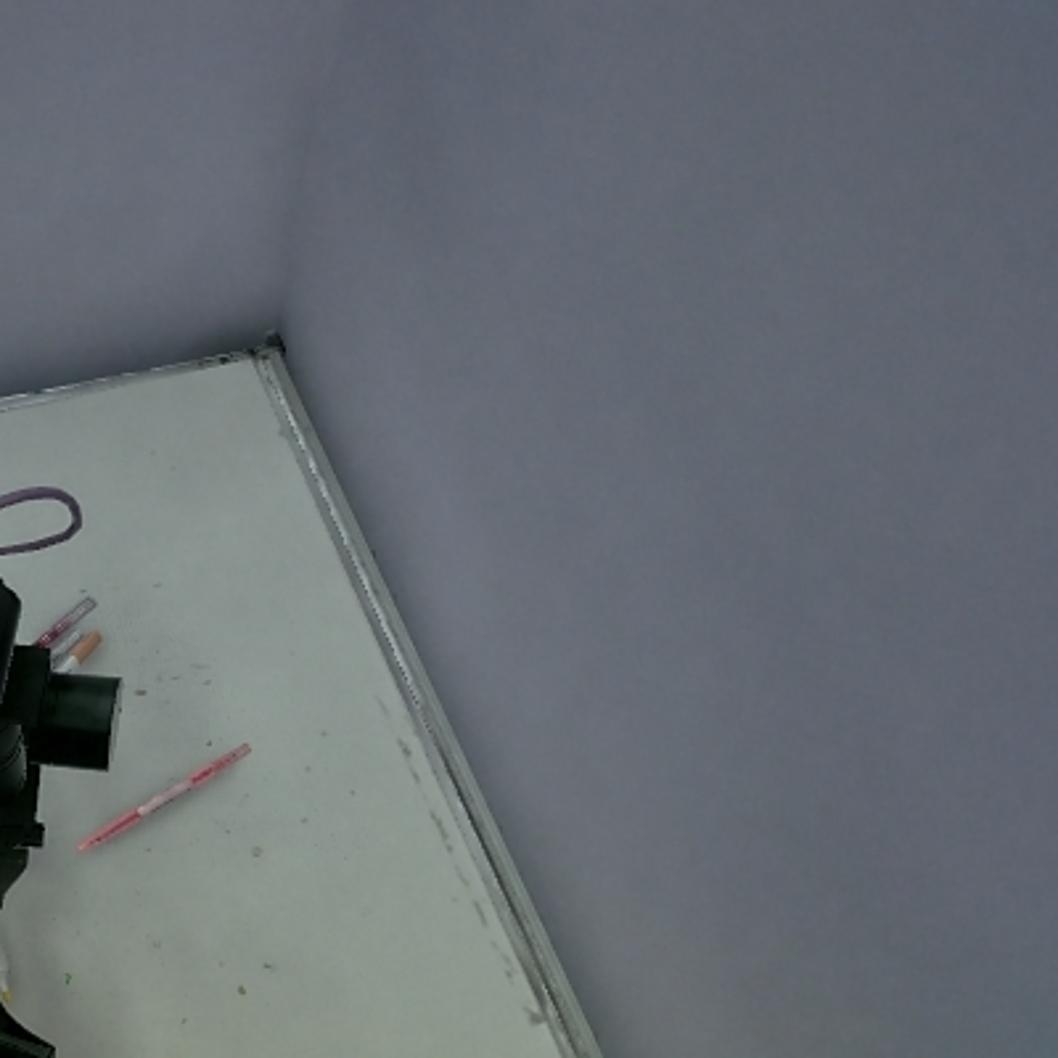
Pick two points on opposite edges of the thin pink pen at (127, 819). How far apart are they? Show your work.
Actual size ≈ 12.4 cm
Opposite edges: (77, 850), (213, 768)
Size in pixels = √((213 - 77)² + (850 - 768)²) = 159 px
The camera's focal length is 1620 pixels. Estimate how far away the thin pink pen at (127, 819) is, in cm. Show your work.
Depth = focal length · actual size / size in pixels = 1620 · 12.4 / 159 = 126.3 cm
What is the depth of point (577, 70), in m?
0.943
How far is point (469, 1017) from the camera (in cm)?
119.3
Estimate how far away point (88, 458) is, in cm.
143.9
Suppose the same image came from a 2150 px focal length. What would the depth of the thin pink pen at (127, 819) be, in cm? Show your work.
Depth = focal length · actual size / size in pixels = 2150 · 12.4 / 159 = 167.7 cm
